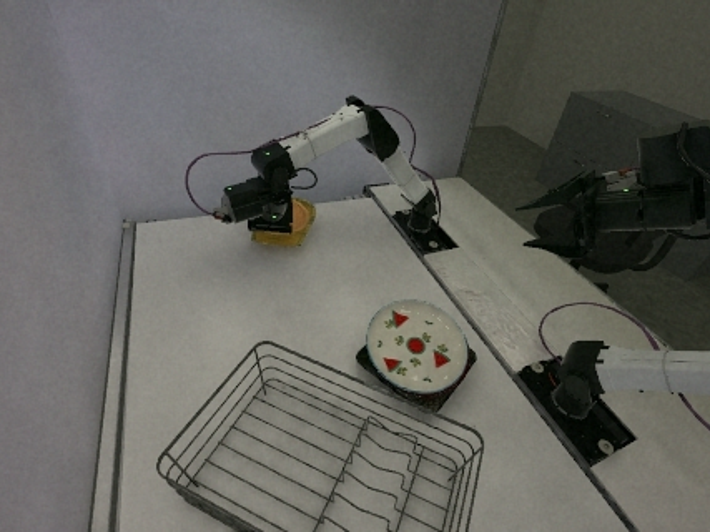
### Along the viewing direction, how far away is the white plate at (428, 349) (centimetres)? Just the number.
76.4

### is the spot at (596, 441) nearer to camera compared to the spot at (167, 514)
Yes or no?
no

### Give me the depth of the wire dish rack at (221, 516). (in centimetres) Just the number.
52.9

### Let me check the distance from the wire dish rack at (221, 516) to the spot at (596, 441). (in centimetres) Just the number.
62.4

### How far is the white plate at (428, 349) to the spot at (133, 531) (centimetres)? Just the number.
53.6

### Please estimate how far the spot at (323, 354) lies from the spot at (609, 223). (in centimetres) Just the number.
55.9

